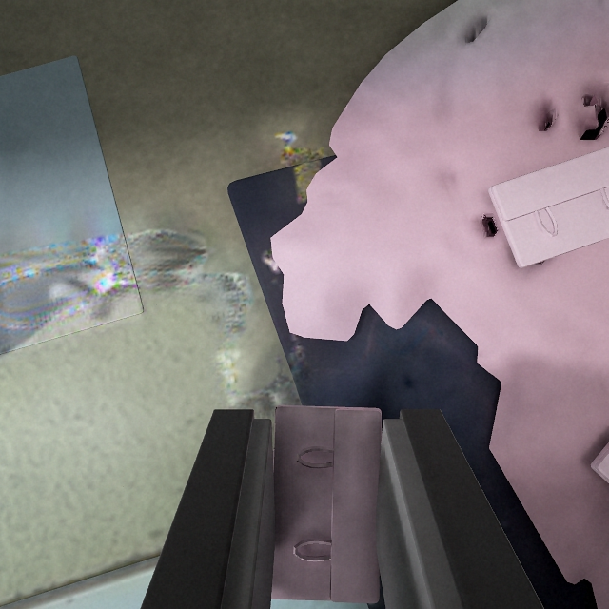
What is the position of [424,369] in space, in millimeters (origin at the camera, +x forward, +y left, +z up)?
(118, -30, -16)

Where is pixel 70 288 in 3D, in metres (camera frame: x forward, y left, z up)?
(0.124, 0.062, 0.004)

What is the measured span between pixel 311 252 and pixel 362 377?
34mm

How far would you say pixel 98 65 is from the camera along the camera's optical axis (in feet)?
0.431

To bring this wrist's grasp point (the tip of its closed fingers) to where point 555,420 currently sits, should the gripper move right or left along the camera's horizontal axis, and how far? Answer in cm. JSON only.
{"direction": "right", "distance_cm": 5.3}

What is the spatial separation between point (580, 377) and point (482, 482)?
1.35 inches

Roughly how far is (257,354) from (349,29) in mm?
94

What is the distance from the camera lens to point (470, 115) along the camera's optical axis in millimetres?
116

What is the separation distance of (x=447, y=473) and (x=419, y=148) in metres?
0.081

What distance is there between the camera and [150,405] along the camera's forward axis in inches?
4.74

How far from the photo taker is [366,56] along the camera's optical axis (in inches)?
5.17

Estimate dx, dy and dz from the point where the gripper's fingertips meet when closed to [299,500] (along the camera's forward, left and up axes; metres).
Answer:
(0.003, 0.005, -0.005)

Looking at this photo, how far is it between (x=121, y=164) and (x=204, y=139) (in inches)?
0.92

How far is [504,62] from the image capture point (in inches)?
4.60

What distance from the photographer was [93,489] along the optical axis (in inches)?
4.65

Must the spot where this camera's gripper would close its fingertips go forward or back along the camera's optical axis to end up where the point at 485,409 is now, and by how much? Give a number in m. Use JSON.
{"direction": "forward", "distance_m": 0.035}

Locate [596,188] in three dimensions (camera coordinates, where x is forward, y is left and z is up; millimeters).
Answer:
(106, -66, 26)

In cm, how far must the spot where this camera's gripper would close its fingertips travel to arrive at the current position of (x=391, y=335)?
4.7

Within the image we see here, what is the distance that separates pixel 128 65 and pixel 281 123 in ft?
0.151

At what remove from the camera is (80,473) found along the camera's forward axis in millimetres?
119

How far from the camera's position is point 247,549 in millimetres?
54

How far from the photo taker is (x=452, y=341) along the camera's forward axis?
0.391ft

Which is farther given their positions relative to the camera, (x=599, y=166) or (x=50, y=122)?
(x=50, y=122)
